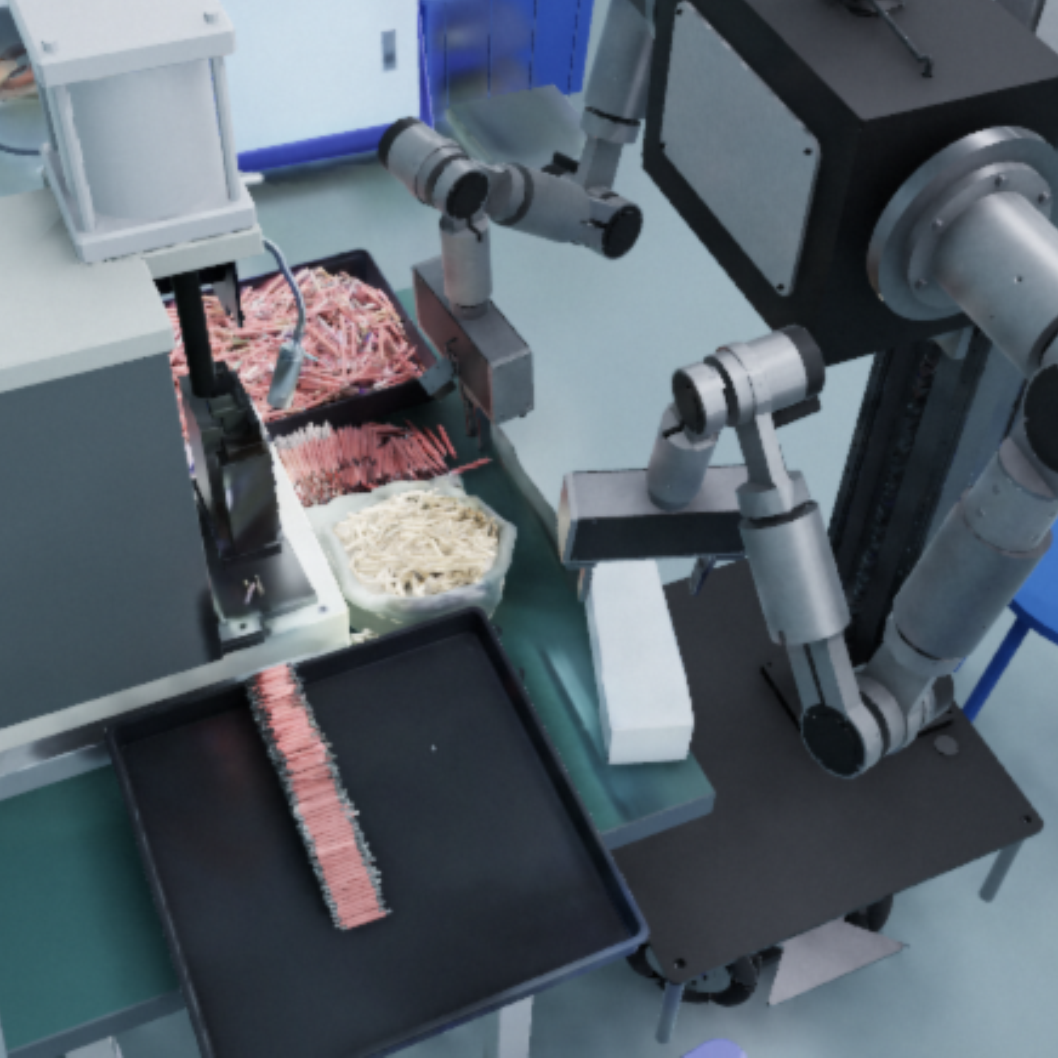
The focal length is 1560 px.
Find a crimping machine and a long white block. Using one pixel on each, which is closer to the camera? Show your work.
Crimping machine: at (52, 542), depth ≈ 115.4 cm
Long white block: at (622, 661), depth ≈ 137.9 cm
Depths: 115.4 < 137.9
Answer: crimping machine
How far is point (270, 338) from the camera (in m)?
1.637
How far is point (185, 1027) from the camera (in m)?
1.945
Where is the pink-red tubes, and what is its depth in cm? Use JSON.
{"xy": [394, 374], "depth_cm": 164.5}
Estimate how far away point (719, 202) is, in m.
1.243
